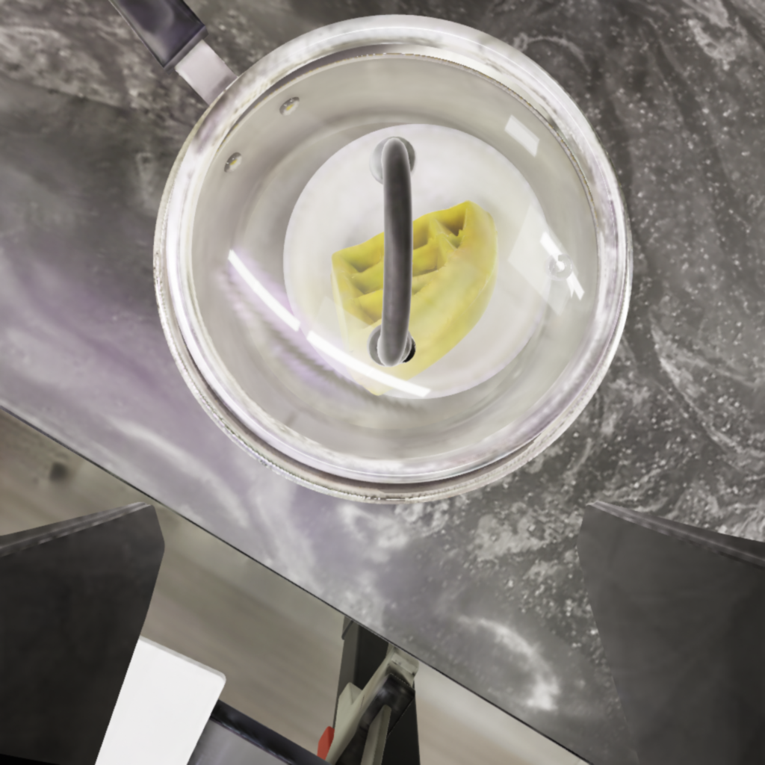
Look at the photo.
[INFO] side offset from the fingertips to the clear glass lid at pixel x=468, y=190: 3.1 centimeters right.
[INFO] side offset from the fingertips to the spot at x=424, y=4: 2.3 centimeters right.
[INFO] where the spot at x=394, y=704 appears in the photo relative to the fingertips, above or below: Below.
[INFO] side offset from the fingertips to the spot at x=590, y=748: 11.2 centimeters right.
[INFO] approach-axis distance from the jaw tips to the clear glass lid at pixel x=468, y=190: 15.3 centimeters.
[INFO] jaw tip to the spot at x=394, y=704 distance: 34.6 centimeters.
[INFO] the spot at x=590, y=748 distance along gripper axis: 9.9 centimeters.
